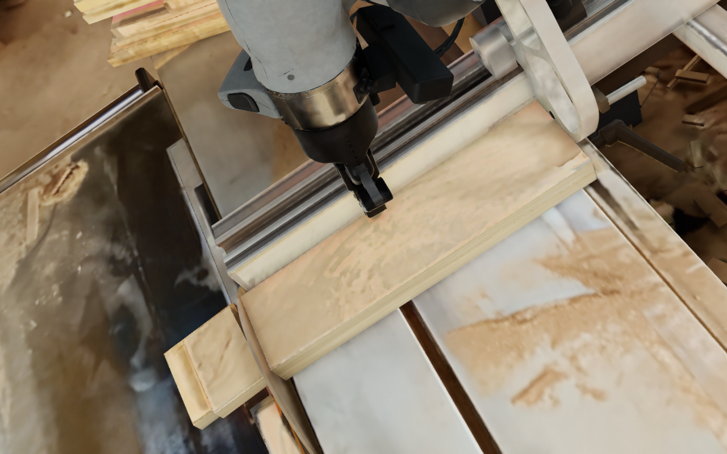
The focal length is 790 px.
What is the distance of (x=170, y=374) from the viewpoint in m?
0.873

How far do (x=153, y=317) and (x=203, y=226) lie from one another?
0.412 ft

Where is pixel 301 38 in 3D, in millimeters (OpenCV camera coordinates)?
(-45, -136, 568)

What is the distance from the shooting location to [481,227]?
30.18 inches

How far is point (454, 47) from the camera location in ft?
3.094

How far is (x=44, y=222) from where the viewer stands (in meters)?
1.084

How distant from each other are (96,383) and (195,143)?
0.331 meters

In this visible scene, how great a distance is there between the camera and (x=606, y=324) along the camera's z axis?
0.708 meters

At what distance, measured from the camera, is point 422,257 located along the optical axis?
30.56 inches

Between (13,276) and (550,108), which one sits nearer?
(550,108)

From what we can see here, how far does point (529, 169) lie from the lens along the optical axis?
77.7cm

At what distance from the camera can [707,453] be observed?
62.6 centimetres

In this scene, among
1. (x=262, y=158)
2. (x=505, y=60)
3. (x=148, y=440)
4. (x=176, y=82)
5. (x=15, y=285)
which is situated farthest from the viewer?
(x=176, y=82)

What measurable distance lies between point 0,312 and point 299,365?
472mm

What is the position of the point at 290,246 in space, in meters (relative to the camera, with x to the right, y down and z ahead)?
(-0.076, 0.020, 0.819)

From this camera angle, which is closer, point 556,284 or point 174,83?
point 556,284

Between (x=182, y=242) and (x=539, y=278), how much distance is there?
0.445m
